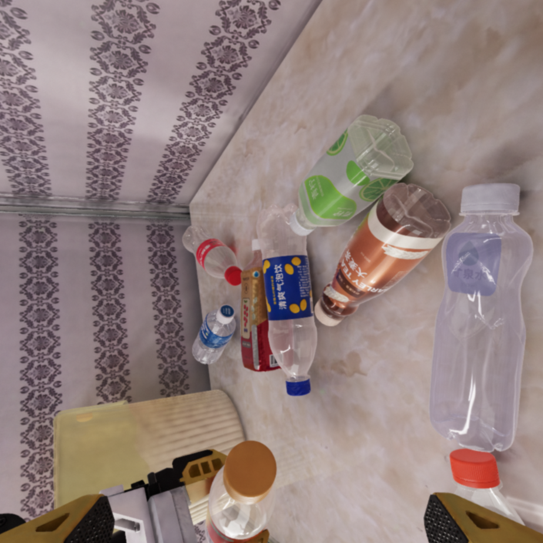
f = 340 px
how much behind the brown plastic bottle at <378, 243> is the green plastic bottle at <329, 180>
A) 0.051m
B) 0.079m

A)

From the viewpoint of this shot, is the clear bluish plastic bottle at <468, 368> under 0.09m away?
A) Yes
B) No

B)

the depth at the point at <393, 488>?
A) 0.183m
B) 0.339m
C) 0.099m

B)

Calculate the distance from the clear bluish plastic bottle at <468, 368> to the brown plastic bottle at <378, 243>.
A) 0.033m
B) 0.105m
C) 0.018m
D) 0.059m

B)

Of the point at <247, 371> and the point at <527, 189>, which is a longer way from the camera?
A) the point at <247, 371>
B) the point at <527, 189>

A)

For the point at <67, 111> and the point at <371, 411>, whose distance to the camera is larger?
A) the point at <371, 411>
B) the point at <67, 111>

B)

